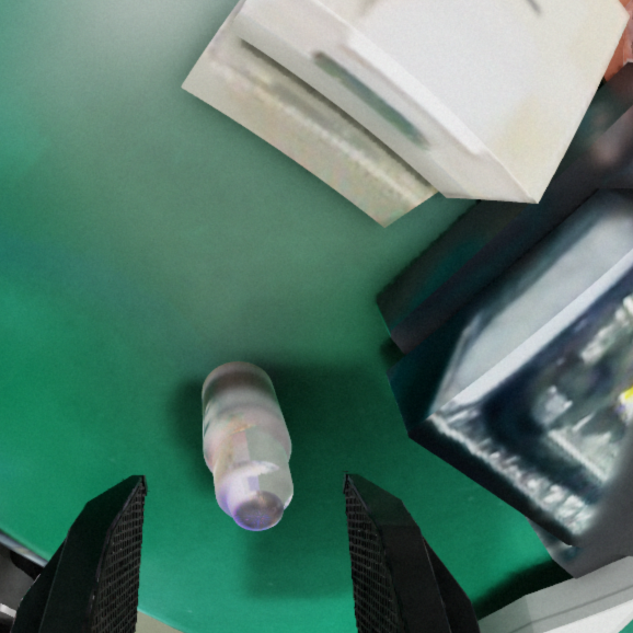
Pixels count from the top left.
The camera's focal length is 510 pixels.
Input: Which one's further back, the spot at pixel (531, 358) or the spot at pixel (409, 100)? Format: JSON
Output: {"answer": "spot at pixel (531, 358)"}
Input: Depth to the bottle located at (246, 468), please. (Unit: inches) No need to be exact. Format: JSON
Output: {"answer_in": 4}
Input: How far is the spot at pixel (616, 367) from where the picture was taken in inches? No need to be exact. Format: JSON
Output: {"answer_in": 4}
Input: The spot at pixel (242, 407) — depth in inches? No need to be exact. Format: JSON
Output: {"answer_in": 5}
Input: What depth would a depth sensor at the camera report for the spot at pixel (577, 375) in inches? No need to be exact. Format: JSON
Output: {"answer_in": 4}
